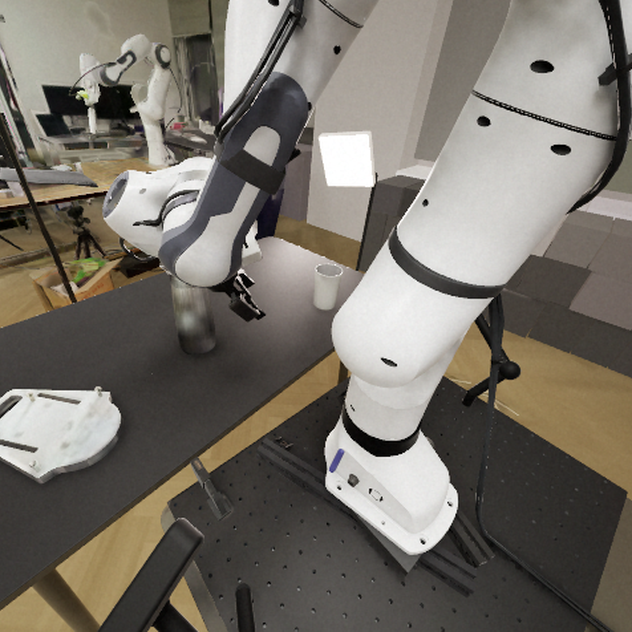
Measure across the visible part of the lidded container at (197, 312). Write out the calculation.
True span ≈ 9.0 cm
Edges: (174, 316), (212, 310)
Span in the image = √((212 - 174)² + (316 - 310)²) = 38 px
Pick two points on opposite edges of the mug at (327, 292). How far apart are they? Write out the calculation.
True span ≈ 14.5 cm
Edges: (326, 310), (329, 264)
Span in the image = √((329 - 326)² + (310 - 264)²) = 46 px
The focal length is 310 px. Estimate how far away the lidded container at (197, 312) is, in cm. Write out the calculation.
Depth = focal length · true span / span in the image = 310 · 9.0 / 38 = 73.4 cm
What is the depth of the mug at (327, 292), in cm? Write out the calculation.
Depth = focal length · true span / span in the image = 310 · 14.5 / 46 = 97.7 cm
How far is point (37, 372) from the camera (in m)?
0.743
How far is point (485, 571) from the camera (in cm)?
46.5
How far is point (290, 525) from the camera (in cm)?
50.6
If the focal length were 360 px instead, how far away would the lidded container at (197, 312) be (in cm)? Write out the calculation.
Depth = focal length · true span / span in the image = 360 · 9.0 / 38 = 85.3 cm
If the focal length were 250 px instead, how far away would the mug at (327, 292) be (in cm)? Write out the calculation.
Depth = focal length · true span / span in the image = 250 · 14.5 / 46 = 78.8 cm
